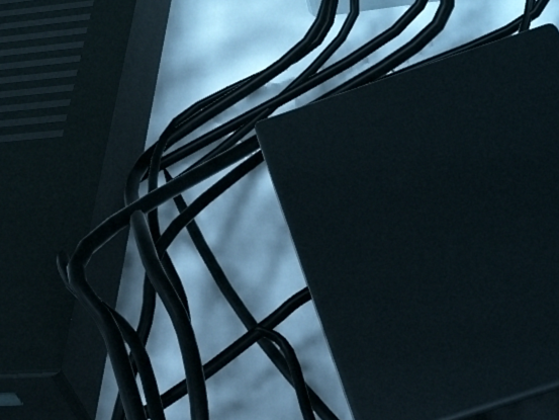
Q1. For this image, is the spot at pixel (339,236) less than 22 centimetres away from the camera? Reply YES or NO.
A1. NO.

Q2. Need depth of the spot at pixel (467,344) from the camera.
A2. Seen from the camera, the spot at pixel (467,344) lies at a depth of 45.5 centimetres.

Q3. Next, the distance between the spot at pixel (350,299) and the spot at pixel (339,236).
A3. The segment joining the spot at pixel (350,299) and the spot at pixel (339,236) has a length of 2.9 centimetres.

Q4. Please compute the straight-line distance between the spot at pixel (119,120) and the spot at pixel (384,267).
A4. The Euclidean distance from the spot at pixel (119,120) to the spot at pixel (384,267) measures 15.5 centimetres.

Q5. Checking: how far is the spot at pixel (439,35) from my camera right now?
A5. The scene depth at the spot at pixel (439,35) is 62.3 centimetres.

